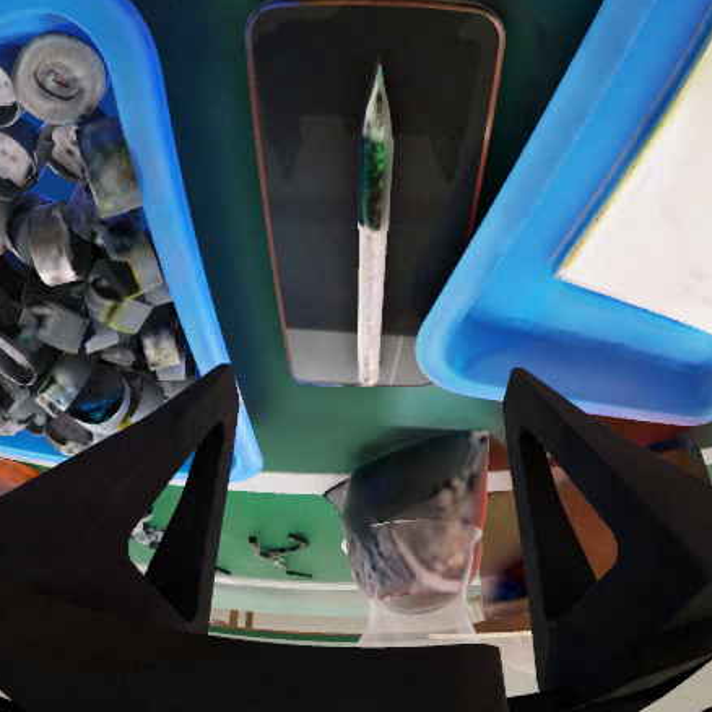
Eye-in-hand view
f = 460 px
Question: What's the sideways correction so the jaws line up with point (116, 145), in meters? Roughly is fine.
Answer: left 0.07 m

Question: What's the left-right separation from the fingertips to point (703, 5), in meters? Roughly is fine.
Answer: right 0.10 m

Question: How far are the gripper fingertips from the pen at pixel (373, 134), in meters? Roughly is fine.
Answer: approximately 0.07 m

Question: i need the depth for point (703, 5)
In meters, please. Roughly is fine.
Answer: approximately 0.09 m

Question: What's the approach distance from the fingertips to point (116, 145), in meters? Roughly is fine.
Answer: approximately 0.02 m

